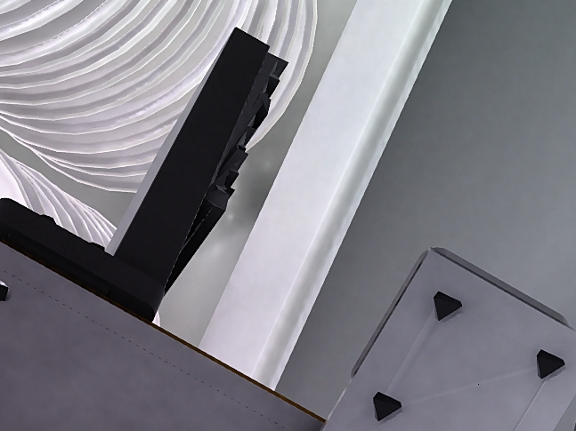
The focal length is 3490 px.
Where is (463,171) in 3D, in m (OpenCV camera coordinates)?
(0.039, -0.010, 0.771)

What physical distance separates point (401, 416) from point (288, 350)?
0.201m

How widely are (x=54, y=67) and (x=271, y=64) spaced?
0.420 feet

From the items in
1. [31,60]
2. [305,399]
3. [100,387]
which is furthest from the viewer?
[305,399]

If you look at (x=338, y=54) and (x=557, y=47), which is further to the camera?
(x=557, y=47)

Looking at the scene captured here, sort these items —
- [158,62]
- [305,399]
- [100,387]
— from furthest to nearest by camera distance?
[305,399] > [158,62] > [100,387]

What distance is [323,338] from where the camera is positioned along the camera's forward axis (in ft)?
2.528

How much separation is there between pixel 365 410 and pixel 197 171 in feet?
0.231

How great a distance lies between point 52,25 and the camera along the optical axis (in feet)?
2.202

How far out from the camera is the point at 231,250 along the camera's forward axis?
0.779 meters

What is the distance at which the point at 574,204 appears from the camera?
761 millimetres

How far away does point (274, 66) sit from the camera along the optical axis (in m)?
0.560

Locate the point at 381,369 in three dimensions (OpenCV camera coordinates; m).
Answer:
(0.013, 0.021, 0.470)

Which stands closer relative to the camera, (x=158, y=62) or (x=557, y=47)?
(x=158, y=62)

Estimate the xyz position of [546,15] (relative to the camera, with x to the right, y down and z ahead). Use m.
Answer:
(0.057, -0.044, 0.775)

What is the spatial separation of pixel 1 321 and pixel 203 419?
1.20 inches

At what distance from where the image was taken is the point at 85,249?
0.493 meters

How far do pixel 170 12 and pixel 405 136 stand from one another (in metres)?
0.093

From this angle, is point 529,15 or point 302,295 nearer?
point 302,295

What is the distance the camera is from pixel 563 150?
765mm

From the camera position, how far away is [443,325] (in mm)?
469

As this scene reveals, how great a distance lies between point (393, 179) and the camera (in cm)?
77.5

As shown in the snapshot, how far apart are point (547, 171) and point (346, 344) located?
58mm
